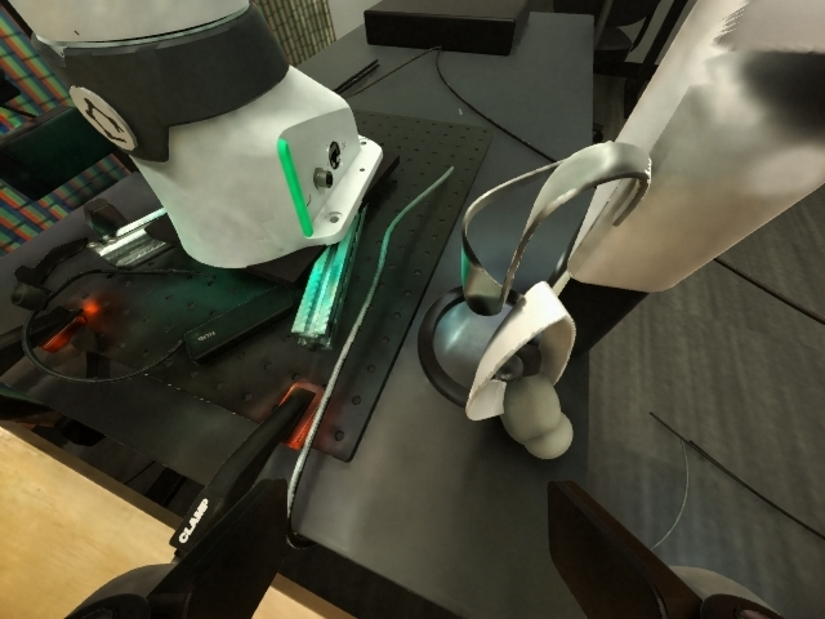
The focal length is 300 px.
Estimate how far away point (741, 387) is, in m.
0.971
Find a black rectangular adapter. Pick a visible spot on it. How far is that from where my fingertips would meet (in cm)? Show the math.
Where the fingertips would meet: pixel (418, 494), depth ~ 8.9 cm
Black rectangular adapter: pixel (215, 330), depth ~ 23.0 cm
Forward = object depth - fingertip depth = 23.0 - 8.9 = 14.1 cm
Right of the fingertips ~ -15.5 cm
Down from the fingertips ~ -4.0 cm
Total distance = sqrt(forward**2 + right**2 + down**2) = sqrt(14.1**2 + (-15.5)**2 + (-4.0)**2) = 21.3 cm
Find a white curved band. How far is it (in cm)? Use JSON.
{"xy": [526, 364], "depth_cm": 16.2}
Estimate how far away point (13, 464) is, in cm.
21.0
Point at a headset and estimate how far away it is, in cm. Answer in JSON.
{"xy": [740, 87], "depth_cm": 7.7}
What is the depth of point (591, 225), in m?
0.134
